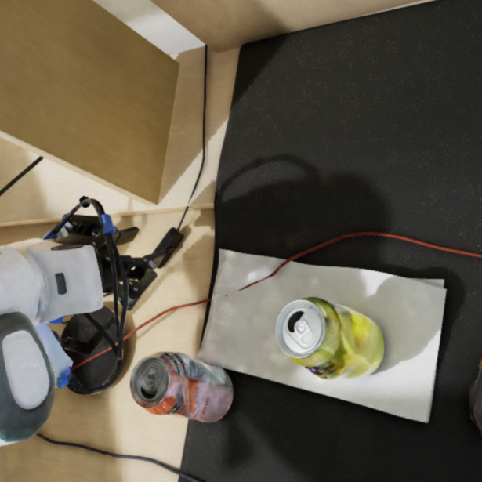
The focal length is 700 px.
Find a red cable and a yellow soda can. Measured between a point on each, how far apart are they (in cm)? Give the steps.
Red cable: at (288, 261), depth ~ 80.1 cm
Yellow soda can: at (342, 342), depth ~ 64.2 cm
Gap in the image plane ~ 6.2 cm
Depth gap = 80.1 - 64.2 = 15.9 cm
Straight-line distance = sqrt(gap in the image plane**2 + depth gap**2) = sqrt(6.2**2 + 15.9**2) = 17.1 cm
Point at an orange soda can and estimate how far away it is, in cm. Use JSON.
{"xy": [160, 393], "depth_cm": 73.4}
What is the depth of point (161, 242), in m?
0.93
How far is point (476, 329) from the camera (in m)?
0.67
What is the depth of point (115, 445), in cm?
89.8
